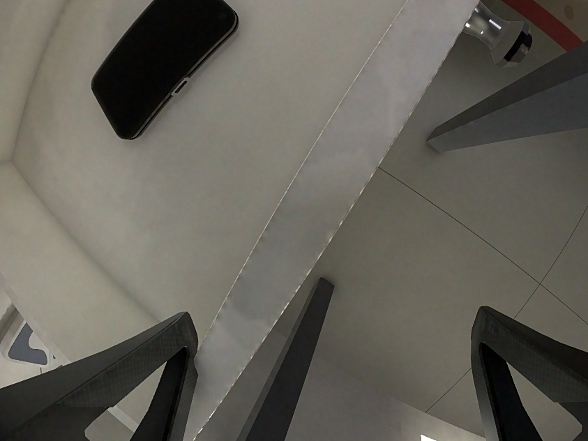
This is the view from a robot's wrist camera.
[INFO] proximity winner the point at 503,129 vs the black case near 130,72: The black case near 130,72
[INFO] direct distance the black case near 130,72–the point at 503,129: 0.35 metres
[INFO] the point at 510,251–the point at 412,421 distance: 0.55 metres
[INFO] farther item, the point at 510,251 vs the point at 72,31: The point at 510,251
[INFO] the point at 470,139 z-depth: 0.40 metres
[INFO] the point at 3,342 depth from viewpoint: 0.23 metres
[INFO] the point at 259,192 range from camera: 0.18 metres
